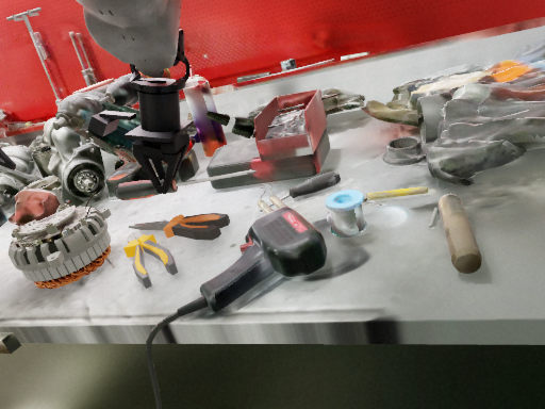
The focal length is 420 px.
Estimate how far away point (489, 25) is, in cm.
86.5
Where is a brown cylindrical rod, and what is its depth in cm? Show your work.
Position in the image: (460, 245)
Edge pixels: (446, 237), (472, 229)
Size in the image = sqrt((472 - 446)**2 + (237 - 229)**2) = 27 px
True size ~ 2.8 cm
Depth = focal length * true size / size in the image = 420 * 2.8 / 27 = 43.6 cm
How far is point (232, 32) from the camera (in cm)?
99.2
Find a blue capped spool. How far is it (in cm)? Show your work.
Position in the image: (349, 219)
Edge pixels: (343, 190), (348, 237)
Size in the image = sqrt((348 - 343)**2 + (237 - 190)**2) = 47 px
True size ~ 6.1 cm
Depth = focal length * true size / size in the image = 420 * 6.1 / 47 = 54.5 cm
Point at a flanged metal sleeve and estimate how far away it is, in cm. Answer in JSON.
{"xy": [413, 154], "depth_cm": 67.5}
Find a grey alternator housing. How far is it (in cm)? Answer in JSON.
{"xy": [73, 240], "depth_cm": 57.2}
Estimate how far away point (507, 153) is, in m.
0.537
